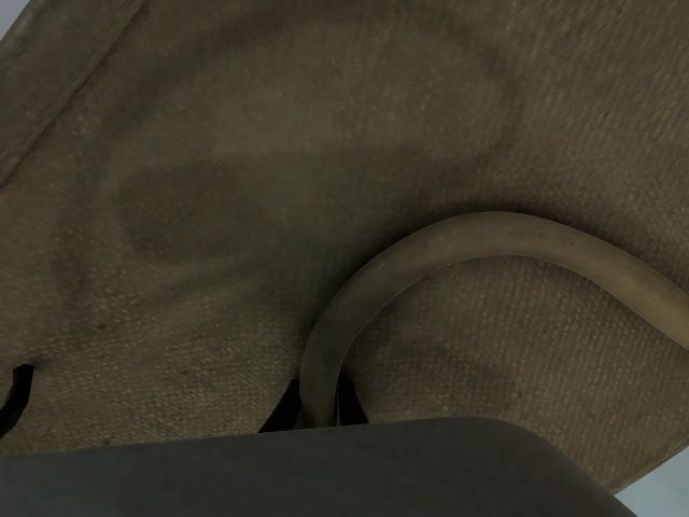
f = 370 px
**Question:** Who's closer to the camera, the spot at pixel x=436, y=307 or the spot at pixel x=38, y=251?
**Answer:** The spot at pixel x=38, y=251.

**Question:** The spot at pixel x=682, y=357 from the spot at pixel x=436, y=307, distance in inches?
**Answer:** 4 inches.

**Question:** From where this photo was taken, how far away is the spot at pixel x=290, y=101 in inches?
**Answer:** 4 inches.

**Question:** Q: distance between the spot at pixel x=406, y=45 and the spot at pixel x=71, y=265 in inches?
**Answer:** 5 inches.

**Question:** So how far is the spot at pixel x=271, y=1 from the spot at pixel x=38, y=251 in inches?
**Answer:** 4 inches.

**Question:** The spot at pixel x=71, y=265: more than 2.4 inches from the lens or not? (yes/no)
**Answer:** Yes.

**Question:** Depth of the spot at pixel x=682, y=357 from the viewer in inches?
**Answer:** 6 inches.

